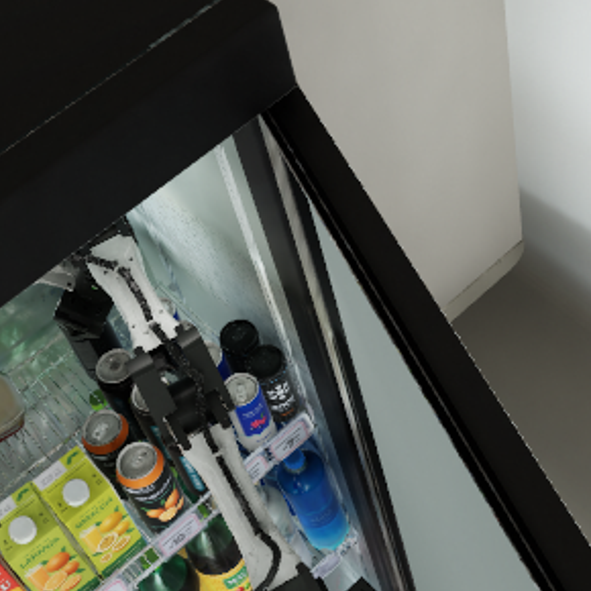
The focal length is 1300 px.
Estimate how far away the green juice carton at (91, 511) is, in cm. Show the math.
Real size ≈ 7.4 cm
Endpoints: (67, 529), (117, 493)
Apparent size = √((117 − 67)² + (529 − 493)²) = 62 px
Depth = focal length × real size / apparent size = 1300 × 7.4 / 62 = 155.2 cm
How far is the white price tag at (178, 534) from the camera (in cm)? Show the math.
Real size ≈ 7.4 cm
Endpoints: (158, 552), (201, 514)
Apparent size = √((201 − 158)² + (552 − 514)²) = 57 px
Depth = focal length × real size / apparent size = 1300 × 7.4 / 57 = 168.8 cm
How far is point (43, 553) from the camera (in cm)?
160.4
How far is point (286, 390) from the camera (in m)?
1.793
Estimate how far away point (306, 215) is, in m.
1.395
